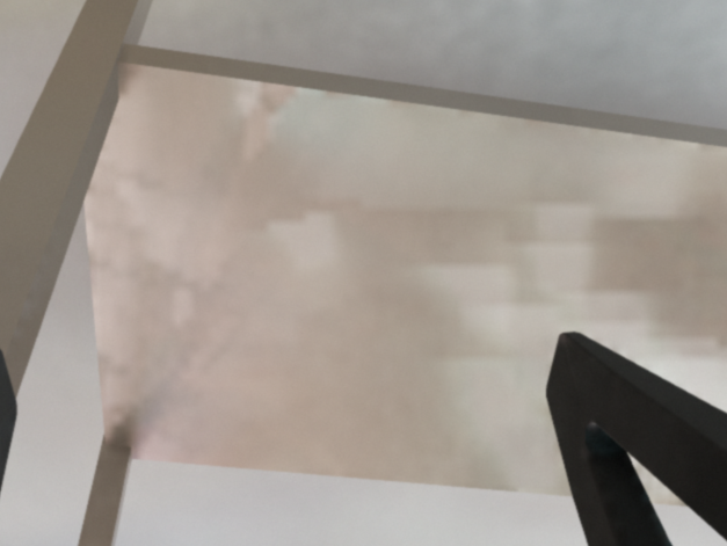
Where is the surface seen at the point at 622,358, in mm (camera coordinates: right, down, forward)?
(37, 12, 107)

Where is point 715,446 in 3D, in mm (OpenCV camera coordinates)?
(38, 19, 82)

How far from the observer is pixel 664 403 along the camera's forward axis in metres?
0.09

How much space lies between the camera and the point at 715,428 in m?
0.09

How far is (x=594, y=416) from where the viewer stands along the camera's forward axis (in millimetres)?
108

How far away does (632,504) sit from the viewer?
0.11 metres

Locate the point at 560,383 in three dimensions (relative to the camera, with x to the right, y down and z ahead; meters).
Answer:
(0.032, 0.018, 0.120)

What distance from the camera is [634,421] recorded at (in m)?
0.10

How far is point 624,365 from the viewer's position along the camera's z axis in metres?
0.10

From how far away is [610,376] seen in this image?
0.10 meters

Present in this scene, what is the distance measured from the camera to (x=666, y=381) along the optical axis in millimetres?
99

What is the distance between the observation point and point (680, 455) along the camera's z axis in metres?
0.09

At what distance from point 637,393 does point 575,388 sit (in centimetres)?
1.8

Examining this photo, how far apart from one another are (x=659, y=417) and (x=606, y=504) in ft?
0.07

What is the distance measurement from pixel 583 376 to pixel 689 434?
2.5cm

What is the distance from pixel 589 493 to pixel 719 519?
30 millimetres
